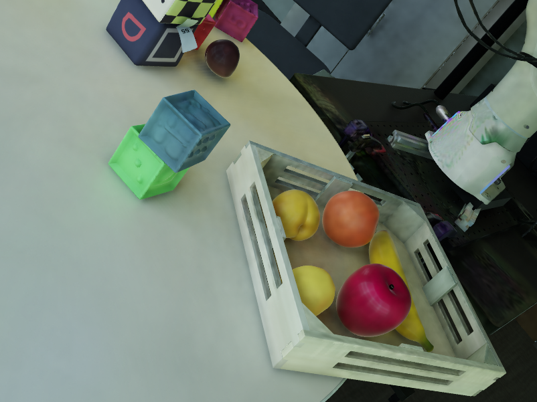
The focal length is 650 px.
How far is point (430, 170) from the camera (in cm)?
128.7
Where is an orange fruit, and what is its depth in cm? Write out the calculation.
Location: (357, 225)
Edge pixels: (341, 246), (359, 192)
Size in the image = sqrt((359 - 341)^2 + (246 - 192)^2) = 57 px
Actual size: about 7.1 cm
Distance = focal length * actual size / size in the image = 650 * 7.1 / 57 = 81.0 cm
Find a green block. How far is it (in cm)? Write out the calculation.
Location: (136, 165)
Edge pixels: (121, 141), (171, 190)
Size in the image = sqrt((171 - 121)^2 + (190 - 141)^2) = 70 px
Actual size: about 7.8 cm
Distance = focal length * actual size / size in the image = 650 * 7.8 / 70 = 72.4 cm
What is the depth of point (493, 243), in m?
1.263
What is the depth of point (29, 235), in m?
0.552
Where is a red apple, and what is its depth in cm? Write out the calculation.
Location: (357, 298)
Edge pixels: (346, 328), (399, 275)
Size in the image = sqrt((399 - 346)^2 + (328 - 275)^2) = 75 px
Actual size: about 8.2 cm
Distance = focal length * actual size / size in the image = 650 * 8.2 / 75 = 71.1 cm
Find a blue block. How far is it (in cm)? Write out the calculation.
Location: (199, 126)
Edge pixels: (158, 155), (208, 103)
Size in the image = sqrt((208 - 158)^2 + (155 - 103)^2) = 72 px
Actual size: about 7.5 cm
Distance = focal length * actual size / size in the image = 650 * 7.5 / 72 = 67.7 cm
